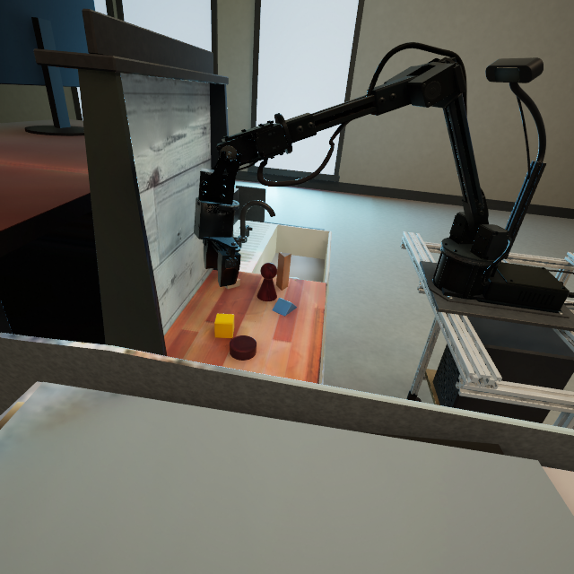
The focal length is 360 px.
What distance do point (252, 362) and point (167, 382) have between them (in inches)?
10.32

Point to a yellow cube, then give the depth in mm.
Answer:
(223,326), 554 mm

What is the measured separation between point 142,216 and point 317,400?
264 millimetres

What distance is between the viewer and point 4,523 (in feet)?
0.501

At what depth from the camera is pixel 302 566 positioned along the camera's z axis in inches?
5.83

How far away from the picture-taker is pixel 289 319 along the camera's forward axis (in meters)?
0.628

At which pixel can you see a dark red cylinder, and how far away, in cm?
(246, 349), 52.0 cm

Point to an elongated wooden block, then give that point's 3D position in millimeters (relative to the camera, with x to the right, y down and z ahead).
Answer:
(281, 279), at (-12, -15, 709)

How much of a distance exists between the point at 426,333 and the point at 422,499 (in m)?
1.523

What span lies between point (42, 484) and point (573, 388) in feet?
5.597

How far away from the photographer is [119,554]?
14.6cm

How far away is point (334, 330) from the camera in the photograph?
1550 mm

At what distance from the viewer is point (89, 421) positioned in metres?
0.201

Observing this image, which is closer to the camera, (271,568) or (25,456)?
(271,568)

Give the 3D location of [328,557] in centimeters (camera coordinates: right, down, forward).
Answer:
(1.8, 11.5, 15.2)

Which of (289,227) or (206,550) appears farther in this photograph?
(289,227)

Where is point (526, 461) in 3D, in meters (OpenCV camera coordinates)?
(0.136, 0.099, 0.202)

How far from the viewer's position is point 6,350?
0.274 meters

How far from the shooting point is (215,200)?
0.462 metres

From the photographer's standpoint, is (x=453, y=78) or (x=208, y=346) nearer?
(x=453, y=78)
